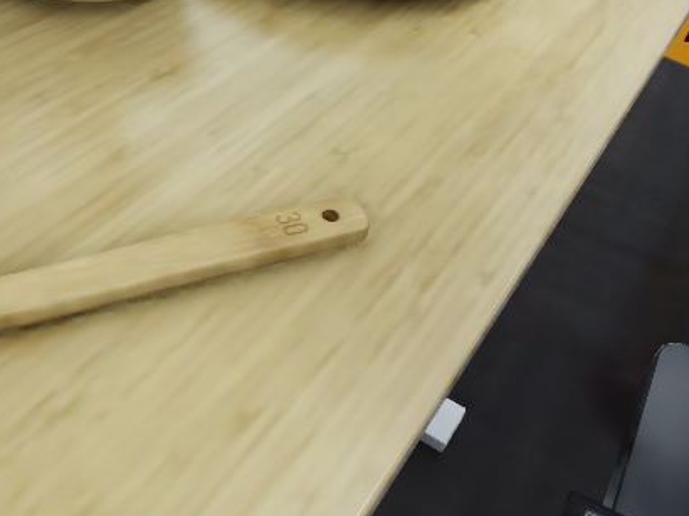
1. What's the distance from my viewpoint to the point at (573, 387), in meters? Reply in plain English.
Approximately 1.36 meters.
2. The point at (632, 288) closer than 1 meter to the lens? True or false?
false
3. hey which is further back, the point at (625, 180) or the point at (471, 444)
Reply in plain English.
That would be the point at (625, 180).
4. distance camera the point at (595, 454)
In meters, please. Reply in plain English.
Maybe 1.27 meters.
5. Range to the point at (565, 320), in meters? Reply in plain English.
It's about 1.46 meters away.
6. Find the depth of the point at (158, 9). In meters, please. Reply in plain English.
0.45 meters.
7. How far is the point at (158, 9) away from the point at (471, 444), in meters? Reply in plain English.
Roughly 0.96 meters in a straight line.
